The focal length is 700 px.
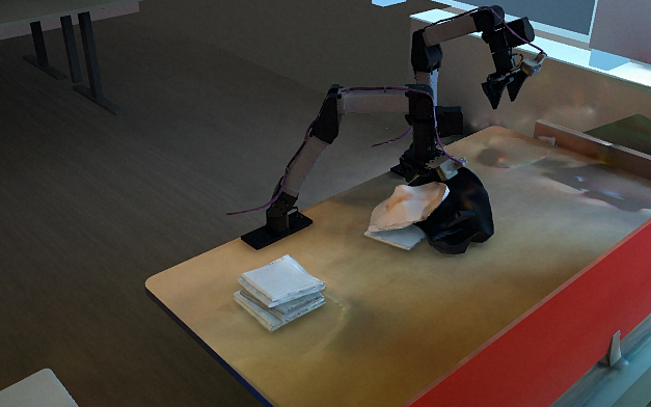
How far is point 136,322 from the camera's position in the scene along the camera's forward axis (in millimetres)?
2822

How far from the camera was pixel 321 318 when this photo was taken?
1708 millimetres

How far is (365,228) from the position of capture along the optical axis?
2056mm

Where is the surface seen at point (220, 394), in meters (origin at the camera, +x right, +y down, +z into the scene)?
(-0.371, 0.674, 2.490)

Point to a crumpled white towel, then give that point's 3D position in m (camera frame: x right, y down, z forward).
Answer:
(395, 212), at (0.194, 0.025, 1.968)

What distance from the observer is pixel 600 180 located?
7.611 feet

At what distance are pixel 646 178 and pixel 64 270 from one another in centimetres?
238.6

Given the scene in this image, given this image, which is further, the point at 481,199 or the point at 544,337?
the point at 481,199

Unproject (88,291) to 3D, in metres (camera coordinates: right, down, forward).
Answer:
(-1.008, 0.374, 2.995)

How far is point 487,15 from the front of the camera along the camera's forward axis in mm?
1985

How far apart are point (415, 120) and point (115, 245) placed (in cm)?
197.0

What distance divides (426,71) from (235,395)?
1293mm

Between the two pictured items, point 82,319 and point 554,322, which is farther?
point 82,319

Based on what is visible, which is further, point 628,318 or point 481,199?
point 481,199

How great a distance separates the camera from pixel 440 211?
1.939 m

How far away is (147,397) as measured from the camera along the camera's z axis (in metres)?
2.476

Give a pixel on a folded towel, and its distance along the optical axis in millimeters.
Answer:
(291, 277), 1722 millimeters

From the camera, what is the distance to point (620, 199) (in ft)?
7.247

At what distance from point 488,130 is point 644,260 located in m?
1.291
